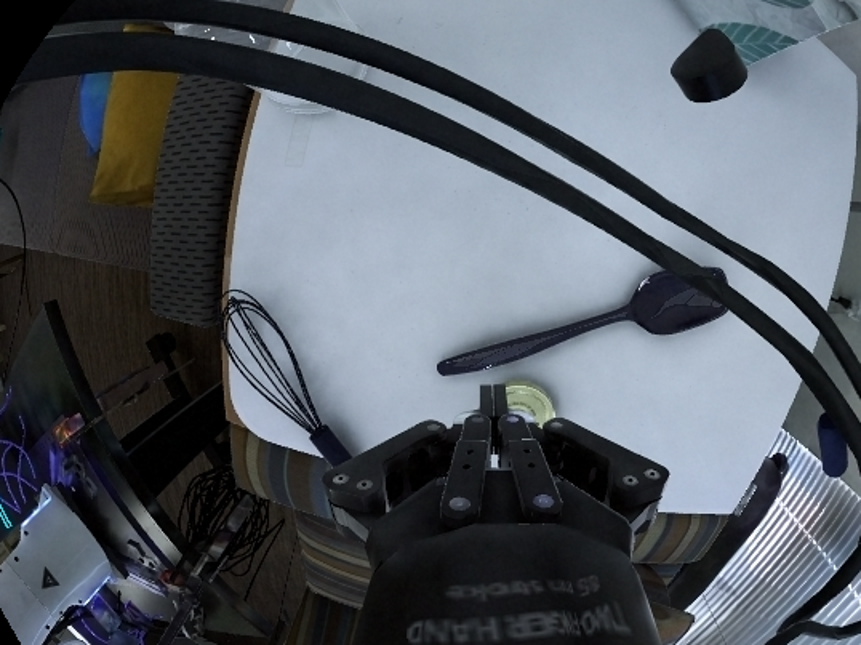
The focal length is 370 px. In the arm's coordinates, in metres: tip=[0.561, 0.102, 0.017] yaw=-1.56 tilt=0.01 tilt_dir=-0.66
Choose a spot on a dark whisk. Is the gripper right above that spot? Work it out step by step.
Dark whisk: at (322, 436)
Where the gripper would land: (488, 351)
Gap right in the image ≈ -0.144 m
Gap up in the image ≈ -0.071 m
Image right, in the arm's axes = (cos(yaw), sin(yaw)) = (cos(-1.56), sin(-1.56)) = (0.011, -1.000)
Image up, in the arm's axes = (-sin(yaw), cos(yaw)) = (1.000, 0.011)
Move = gap right × image right + gap up × image up = -0.144 × (0.011, -1.000) + (-0.071) × (1.000, 0.011) = (-0.073, 0.143) m
Goal = tip + move = (0.561, 0.102) + (-0.073, 0.143) = (0.488, 0.245) m
Distance to move = √((-0.073)² + 0.143²) = 0.161 m
Lined up (within 0.02 m)? 0.161 ≥ 0.02, so no
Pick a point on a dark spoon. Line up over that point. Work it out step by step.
Dark spoon: at (685, 308)
Where the gripper would land: (488, 351)
Gap right in the image ≈ 0.166 m
Gap up in the image ≈ 0.037 m
Image right, in the arm's axes = (cos(yaw), sin(yaw)) = (cos(-1.56), sin(-1.56)) = (0.011, -1.000)
Image up, in the arm's axes = (-sin(yaw), cos(yaw)) = (1.000, 0.011)
Move = gap right × image right + gap up × image up = 0.166 × (0.011, -1.000) + 0.037 × (1.000, 0.011) = (0.039, -0.166) m
Goal = tip + move = (0.561, 0.102) + (0.039, -0.166) = (0.600, -0.064) m
Distance to move = √(0.039² + (-0.166)²) = 0.171 m
Lined up already (within 0.02 m)? 0.171 ≥ 0.02, so no
